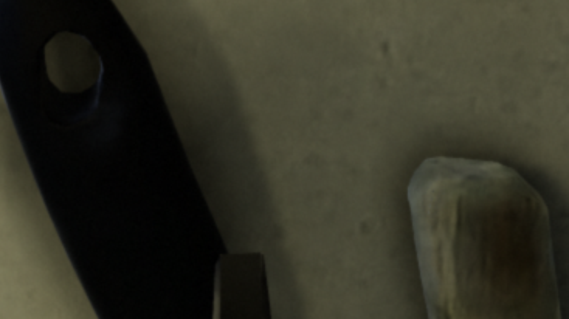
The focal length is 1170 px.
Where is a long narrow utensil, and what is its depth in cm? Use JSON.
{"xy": [518, 312], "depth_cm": 22.5}
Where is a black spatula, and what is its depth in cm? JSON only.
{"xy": [87, 168], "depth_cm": 20.2}
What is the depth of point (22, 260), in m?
0.235
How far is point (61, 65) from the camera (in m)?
0.223
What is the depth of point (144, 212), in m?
0.206
